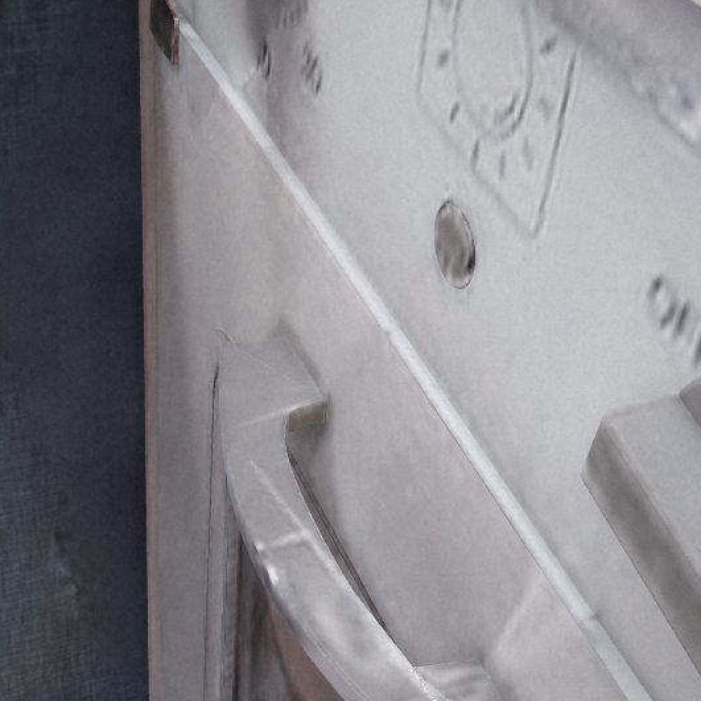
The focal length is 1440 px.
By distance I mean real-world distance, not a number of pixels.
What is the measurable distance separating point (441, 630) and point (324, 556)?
0.025 metres

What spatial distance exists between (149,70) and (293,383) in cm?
13.3

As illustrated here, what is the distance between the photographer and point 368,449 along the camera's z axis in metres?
0.274

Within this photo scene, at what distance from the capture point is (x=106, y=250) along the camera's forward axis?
1.766 feet

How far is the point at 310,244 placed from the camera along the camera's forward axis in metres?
0.284

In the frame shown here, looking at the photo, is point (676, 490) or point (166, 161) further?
point (166, 161)

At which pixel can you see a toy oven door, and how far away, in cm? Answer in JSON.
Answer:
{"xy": [313, 436], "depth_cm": 30.4}

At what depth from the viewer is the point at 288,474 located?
0.274 meters

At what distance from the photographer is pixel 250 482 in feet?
0.891

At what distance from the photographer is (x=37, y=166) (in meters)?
0.506

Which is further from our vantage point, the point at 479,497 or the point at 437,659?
the point at 437,659

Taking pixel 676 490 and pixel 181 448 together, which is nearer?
pixel 676 490

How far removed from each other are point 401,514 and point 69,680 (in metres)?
0.455

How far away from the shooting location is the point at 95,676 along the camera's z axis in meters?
0.683

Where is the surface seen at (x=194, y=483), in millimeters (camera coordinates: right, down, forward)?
(-45, 38, 415)

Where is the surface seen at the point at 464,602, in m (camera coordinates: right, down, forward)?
(0.019, 0.043, 0.244)

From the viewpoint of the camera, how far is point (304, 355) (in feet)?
0.985

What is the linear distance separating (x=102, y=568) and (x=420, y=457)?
416mm
